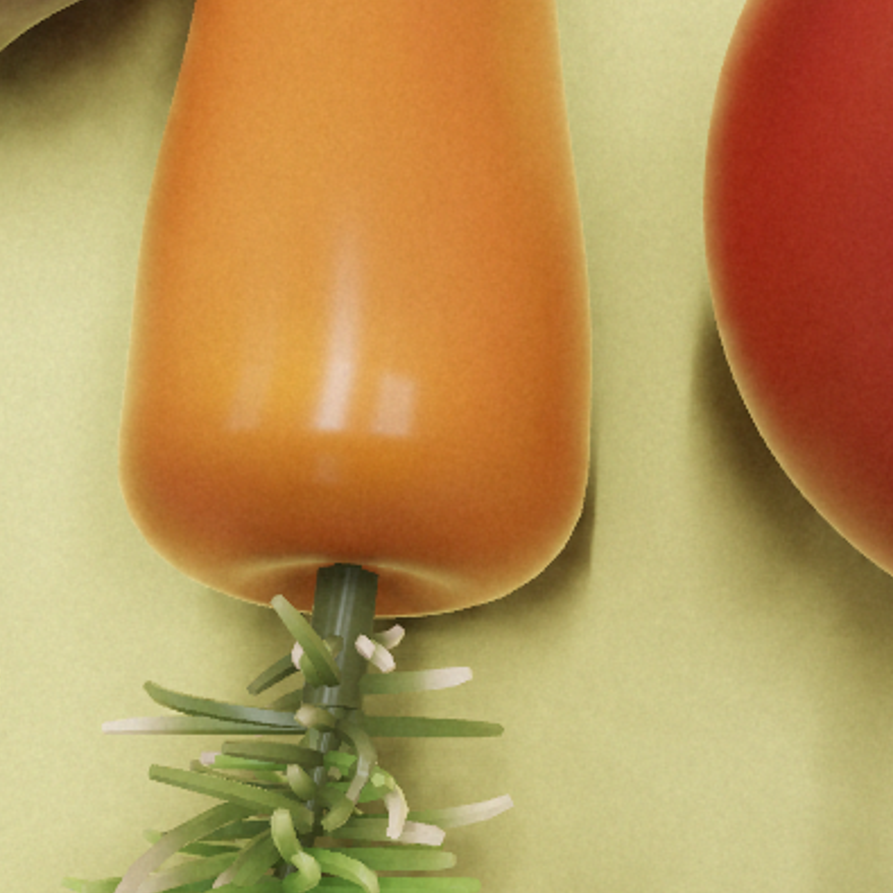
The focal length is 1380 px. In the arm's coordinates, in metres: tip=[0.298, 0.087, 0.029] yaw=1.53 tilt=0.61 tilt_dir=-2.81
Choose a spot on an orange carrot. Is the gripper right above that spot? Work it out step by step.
Orange carrot: at (365, 365)
Where the gripper would land: (610, 687)
Error right in the image ≈ -0.014 m
Error up in the image ≈ 0.024 m
Image right, in the arm's axes = (cos(yaw), sin(yaw)) = (cos(1.53), sin(1.53)) = (0.041, 0.999)
Image up, in the arm's axes = (-sin(yaw), cos(yaw)) = (-0.999, 0.041)
Move = error right × image right + error up × image up = -0.014 × (0.041, 0.999) + 0.024 × (-0.999, 0.041) = (-0.025, -0.013) m
Target = tip + move = (0.298, 0.087) + (-0.025, -0.013) = (0.273, 0.074) m
Length of the move = √((-0.025)² + (-0.013)²) = 0.028 m
Lined up (within 0.02 m)? 0.028 ≥ 0.02, so no
